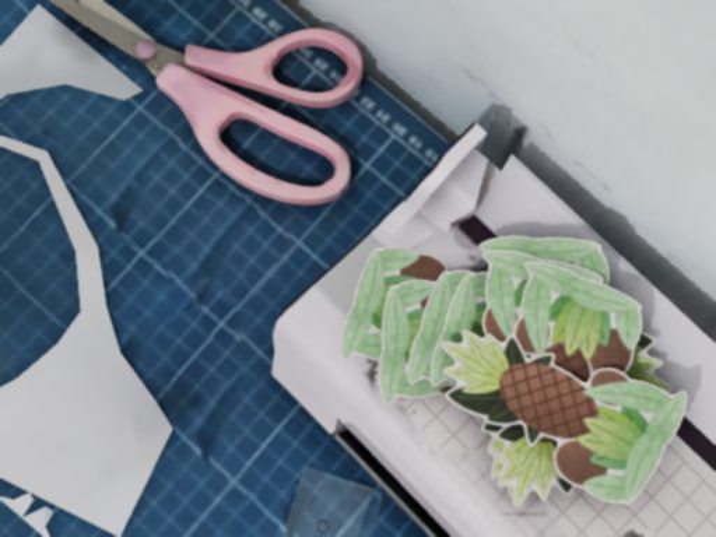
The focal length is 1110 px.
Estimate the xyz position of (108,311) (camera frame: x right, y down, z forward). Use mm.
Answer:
(-113, 19, 503)

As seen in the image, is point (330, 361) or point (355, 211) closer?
point (330, 361)

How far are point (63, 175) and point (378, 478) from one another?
0.667 feet

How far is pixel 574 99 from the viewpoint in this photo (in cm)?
42.1

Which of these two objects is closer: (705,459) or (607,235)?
(705,459)

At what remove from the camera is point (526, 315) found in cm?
42.6

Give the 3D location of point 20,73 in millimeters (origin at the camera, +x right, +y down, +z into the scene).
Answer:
(-161, -93, 529)

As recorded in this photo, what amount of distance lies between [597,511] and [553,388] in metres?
0.051

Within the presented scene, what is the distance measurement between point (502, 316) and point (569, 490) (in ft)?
0.228

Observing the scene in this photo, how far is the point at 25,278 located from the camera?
506 millimetres

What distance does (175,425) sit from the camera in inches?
19.34

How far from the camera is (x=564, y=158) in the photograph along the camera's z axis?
46.9cm

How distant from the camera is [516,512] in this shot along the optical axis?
0.424 meters

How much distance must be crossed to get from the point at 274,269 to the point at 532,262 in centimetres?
13.2

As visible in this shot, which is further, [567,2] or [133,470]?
[133,470]

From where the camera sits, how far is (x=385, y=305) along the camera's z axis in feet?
1.440

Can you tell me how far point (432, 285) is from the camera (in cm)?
44.1
